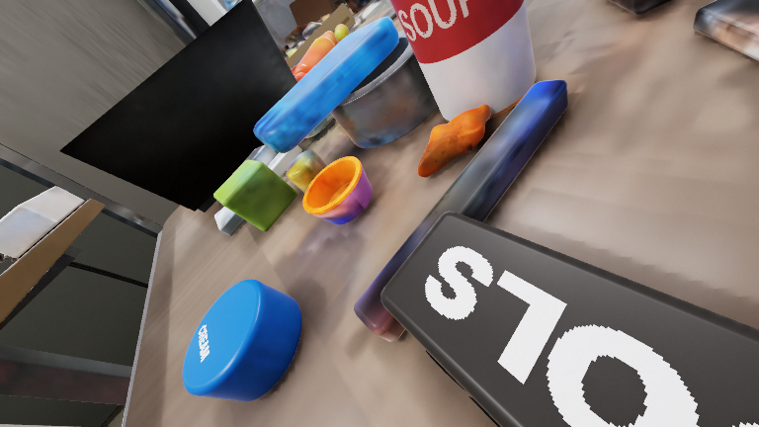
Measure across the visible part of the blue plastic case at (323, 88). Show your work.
Real span ≈ 14.3 cm
Edge pixels: (265, 145), (393, 21)
Apparent span = sqrt((393 - 265)^2 + (145 - 21)^2) = 178 px
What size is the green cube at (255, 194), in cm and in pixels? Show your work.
Real span ≈ 6.4 cm
Edge pixels: (232, 174), (280, 216)
Apparent span = sqrt((280 - 232)^2 + (216 - 174)^2) = 64 px
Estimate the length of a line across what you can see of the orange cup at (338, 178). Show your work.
Real span ≈ 5.3 cm
Edge pixels: (306, 211), (358, 159)
Apparent span = sqrt((358 - 306)^2 + (211 - 159)^2) = 74 px
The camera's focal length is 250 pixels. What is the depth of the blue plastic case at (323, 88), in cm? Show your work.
Depth = focal length * real span / apparent span = 250 * 14.3 / 178 = 20.1 cm
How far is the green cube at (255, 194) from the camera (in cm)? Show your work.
Depth = focal length * real span / apparent span = 250 * 6.4 / 64 = 25.0 cm
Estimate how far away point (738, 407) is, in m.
0.04
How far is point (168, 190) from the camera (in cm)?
35.1
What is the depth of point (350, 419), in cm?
10.7
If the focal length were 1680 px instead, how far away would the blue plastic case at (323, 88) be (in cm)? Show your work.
Depth = focal length * real span / apparent span = 1680 * 14.3 / 178 = 135.0 cm
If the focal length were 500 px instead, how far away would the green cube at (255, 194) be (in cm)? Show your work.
Depth = focal length * real span / apparent span = 500 * 6.4 / 64 = 50.0 cm
